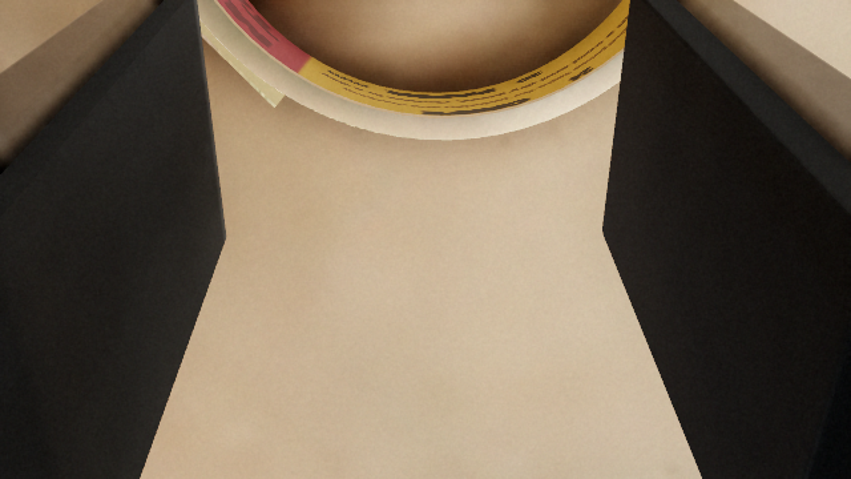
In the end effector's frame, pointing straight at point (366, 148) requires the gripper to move down.
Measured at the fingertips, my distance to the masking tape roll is 3.7 cm.
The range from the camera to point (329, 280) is 16.0 cm.
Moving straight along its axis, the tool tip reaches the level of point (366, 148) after 5.3 cm.
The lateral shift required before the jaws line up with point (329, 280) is 1.6 cm to the left.
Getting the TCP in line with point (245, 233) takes 3.1 cm to the left and 4.2 cm down.
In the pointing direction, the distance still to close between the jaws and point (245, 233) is 5.0 cm.
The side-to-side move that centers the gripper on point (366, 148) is 0.8 cm to the left.
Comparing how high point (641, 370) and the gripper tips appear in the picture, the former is lower.
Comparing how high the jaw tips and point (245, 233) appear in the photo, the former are higher.
